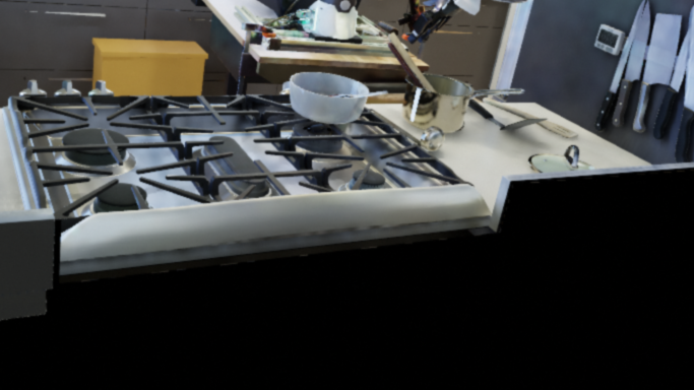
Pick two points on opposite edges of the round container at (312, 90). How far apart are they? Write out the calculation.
Actual size ≈ 16.4 cm
Edges: (289, 92), (364, 104)
Size in the image = sqrt((364 - 289)^2 + (104 - 92)^2) = 76 px
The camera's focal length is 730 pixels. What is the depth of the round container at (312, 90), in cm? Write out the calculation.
Distance from the camera = focal length * actual size / size in the image = 730 * 16.4 / 76 = 157.5 cm
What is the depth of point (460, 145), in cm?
171.1
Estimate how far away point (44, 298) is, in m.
0.952
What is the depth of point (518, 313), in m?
1.436
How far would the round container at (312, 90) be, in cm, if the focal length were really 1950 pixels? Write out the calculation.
Distance from the camera = focal length * actual size / size in the image = 1950 * 16.4 / 76 = 420.8 cm
